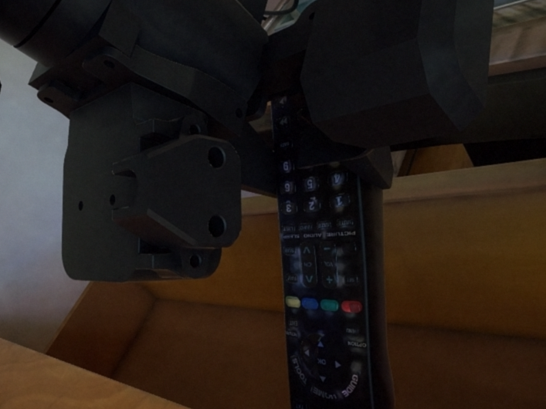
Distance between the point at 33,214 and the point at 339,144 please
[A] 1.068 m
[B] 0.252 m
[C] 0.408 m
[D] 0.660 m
[D] 0.660 m

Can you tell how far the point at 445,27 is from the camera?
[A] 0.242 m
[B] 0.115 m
[B] 0.115 m

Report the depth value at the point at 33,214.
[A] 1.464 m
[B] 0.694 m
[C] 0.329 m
[B] 0.694 m

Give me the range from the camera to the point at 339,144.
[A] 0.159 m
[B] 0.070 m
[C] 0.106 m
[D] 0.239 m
[A] 0.159 m

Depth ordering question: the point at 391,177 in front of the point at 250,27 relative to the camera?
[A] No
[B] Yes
[A] No

